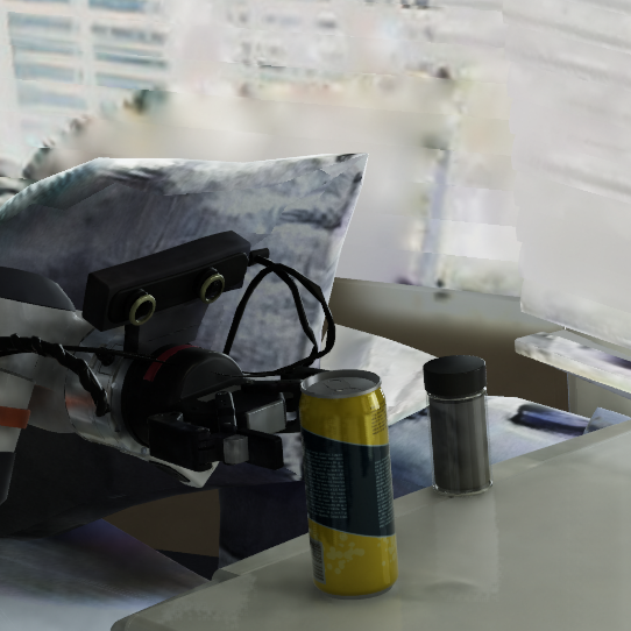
<question>Measure the straight-line distance from the shaker @ (x=466, y=456) to the yellow can @ (x=335, y=498).
(A) 0.21 m
(B) 0.14 m</question>
<answer>A</answer>
<question>What is the distance between the camera and the shaker @ (x=466, y=456)?
(A) 1.58 m
(B) 2.81 m
(C) 5.01 m
(D) 0.89 m</question>
<answer>B</answer>
<question>Could you estimate how far the spot at (x=481, y=367) is from the camera?
(A) 1.52 m
(B) 5.17 m
(C) 2.80 m</question>
<answer>C</answer>
<question>Could you estimate how far the yellow can @ (x=335, y=498) is from the camera?
(A) 8.35 m
(B) 1.47 m
(C) 2.62 m
(D) 4.68 m</question>
<answer>C</answer>
<question>Between the spot at (x=225, y=293) and the spot at (x=460, y=561), which is at greater depth?
(A) the spot at (x=460, y=561)
(B) the spot at (x=225, y=293)</question>
<answer>B</answer>
<question>is the camera less than 1.5 m away from the spot at (x=317, y=405)
(A) No
(B) Yes</question>
<answer>A</answer>
